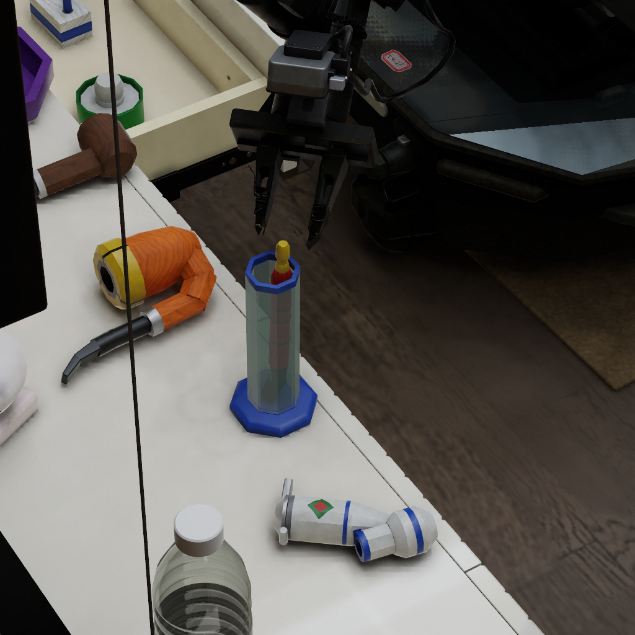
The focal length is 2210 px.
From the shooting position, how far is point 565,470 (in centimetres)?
224.7

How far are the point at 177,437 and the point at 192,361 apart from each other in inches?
3.19

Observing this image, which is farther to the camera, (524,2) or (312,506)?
(524,2)

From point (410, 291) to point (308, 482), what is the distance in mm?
787

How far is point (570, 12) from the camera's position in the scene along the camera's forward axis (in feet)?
7.537

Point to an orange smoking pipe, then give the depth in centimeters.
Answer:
(174, 246), 177.8 centimeters

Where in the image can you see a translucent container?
[276,348]

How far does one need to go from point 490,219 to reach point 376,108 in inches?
6.90

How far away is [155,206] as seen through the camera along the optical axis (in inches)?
74.15

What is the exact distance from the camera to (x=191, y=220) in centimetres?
250.8

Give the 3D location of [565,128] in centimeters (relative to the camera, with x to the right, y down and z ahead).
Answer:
(25.0, -19.1, 222.6)

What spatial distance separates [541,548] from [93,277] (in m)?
0.598

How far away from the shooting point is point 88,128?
1.898m

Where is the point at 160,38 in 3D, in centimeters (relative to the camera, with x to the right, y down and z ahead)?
(-15.9, -28.2, 223.5)

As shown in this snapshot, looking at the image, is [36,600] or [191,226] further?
[191,226]

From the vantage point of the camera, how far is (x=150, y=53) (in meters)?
2.219

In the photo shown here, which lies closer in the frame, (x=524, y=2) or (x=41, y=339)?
(x=41, y=339)

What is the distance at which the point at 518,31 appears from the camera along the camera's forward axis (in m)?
2.299

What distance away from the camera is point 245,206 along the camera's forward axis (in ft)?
8.283
